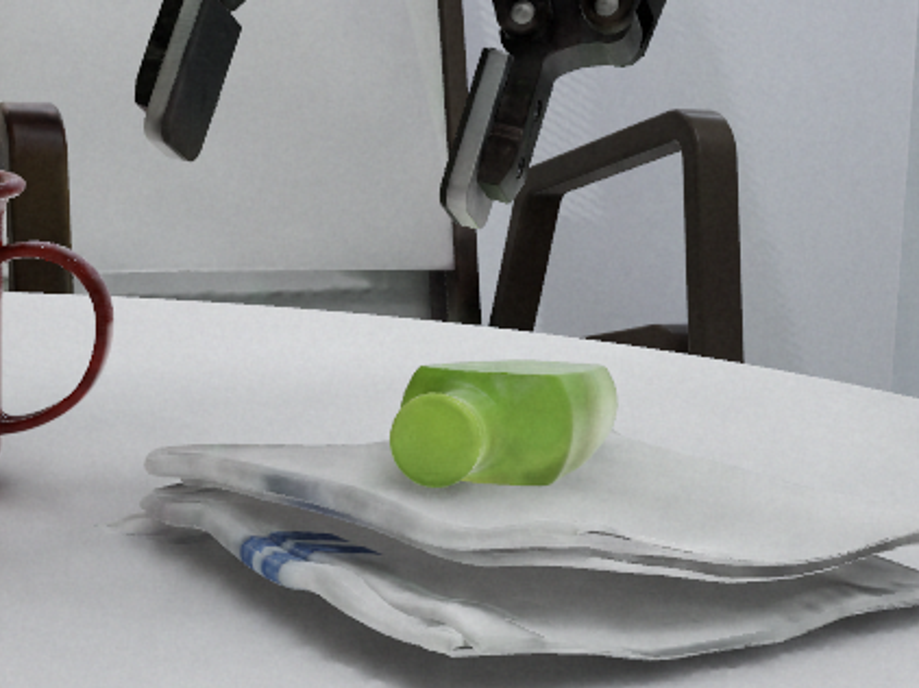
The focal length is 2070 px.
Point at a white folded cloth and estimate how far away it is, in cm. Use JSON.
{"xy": [715, 547], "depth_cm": 44.1}
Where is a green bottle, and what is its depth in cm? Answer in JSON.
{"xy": [501, 397], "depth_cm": 48.9}
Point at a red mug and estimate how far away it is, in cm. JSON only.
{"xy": [48, 251], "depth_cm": 55.6}
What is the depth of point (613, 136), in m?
1.60
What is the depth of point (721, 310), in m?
1.50
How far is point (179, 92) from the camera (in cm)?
47.1
